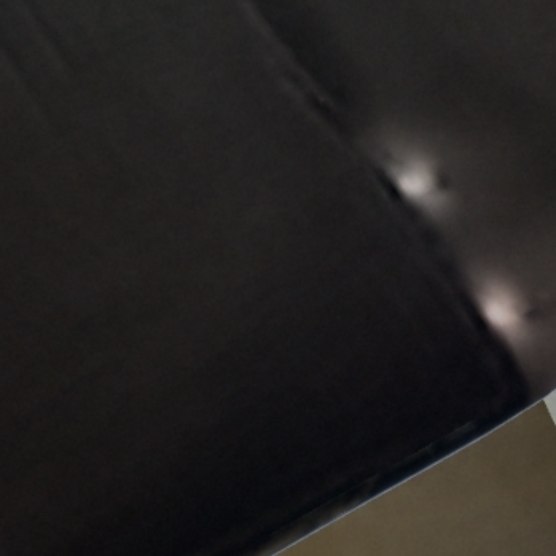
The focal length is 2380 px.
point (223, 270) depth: 46 centimeters
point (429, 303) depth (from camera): 46 centimeters
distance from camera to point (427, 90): 48 centimeters
